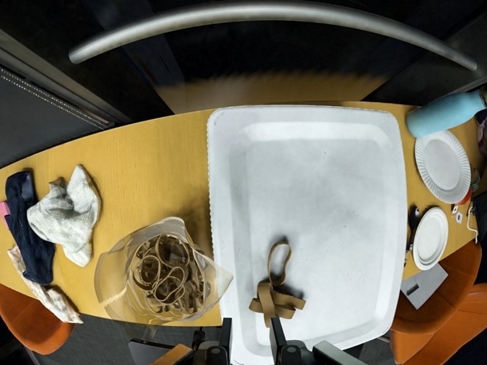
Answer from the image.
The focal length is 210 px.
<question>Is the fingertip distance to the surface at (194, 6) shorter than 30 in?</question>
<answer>yep</answer>
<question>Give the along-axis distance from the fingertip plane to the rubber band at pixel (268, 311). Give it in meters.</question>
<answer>0.058 m</answer>
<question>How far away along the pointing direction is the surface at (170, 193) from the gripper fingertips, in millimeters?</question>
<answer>243 mm</answer>
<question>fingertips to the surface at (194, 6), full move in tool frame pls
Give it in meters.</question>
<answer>0.075 m left, 0.368 m up and 0.055 m forward</answer>
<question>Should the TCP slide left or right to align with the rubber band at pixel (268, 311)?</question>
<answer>right</answer>
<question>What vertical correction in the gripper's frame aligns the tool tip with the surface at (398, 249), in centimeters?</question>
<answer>2.4 cm up</answer>
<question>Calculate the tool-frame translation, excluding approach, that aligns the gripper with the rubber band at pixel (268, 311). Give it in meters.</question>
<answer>0.021 m right and 0.020 m down</answer>
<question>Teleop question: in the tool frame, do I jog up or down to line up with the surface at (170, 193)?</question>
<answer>up</answer>
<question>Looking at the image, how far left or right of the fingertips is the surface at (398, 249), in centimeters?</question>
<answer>21.2 cm right</answer>
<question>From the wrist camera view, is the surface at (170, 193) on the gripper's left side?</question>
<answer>yep</answer>
